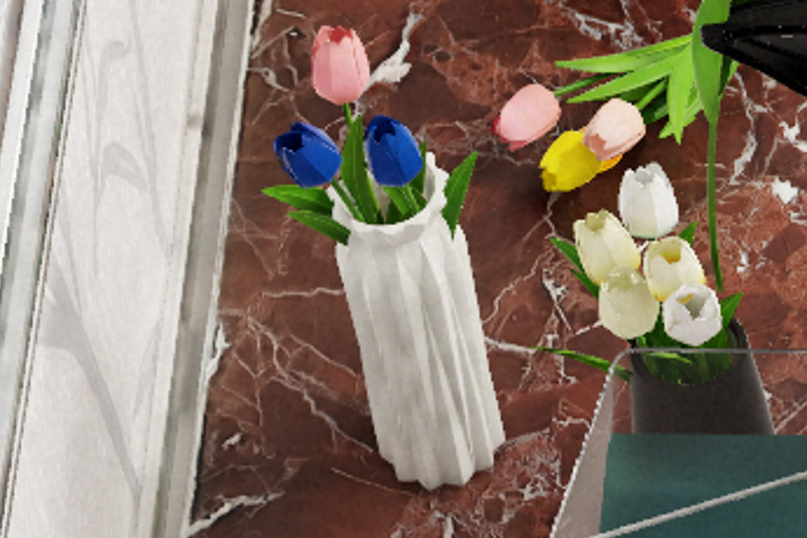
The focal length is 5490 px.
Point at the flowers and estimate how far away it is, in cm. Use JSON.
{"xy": [536, 115], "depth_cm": 356.9}
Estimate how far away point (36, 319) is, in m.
3.093
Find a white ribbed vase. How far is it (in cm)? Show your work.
Pixel: (394, 286)
Endpoints: (357, 338), (479, 311)
Size in the image = sqrt((479 - 357)^2 + (338 - 311)^2) = 125 px
True size: about 7.8 cm
Distance from the camera = focal length * true size / size in the image = 5490 * 7.8 / 125 = 342.6 cm
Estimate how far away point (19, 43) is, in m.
3.218
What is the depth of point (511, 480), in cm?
343.5
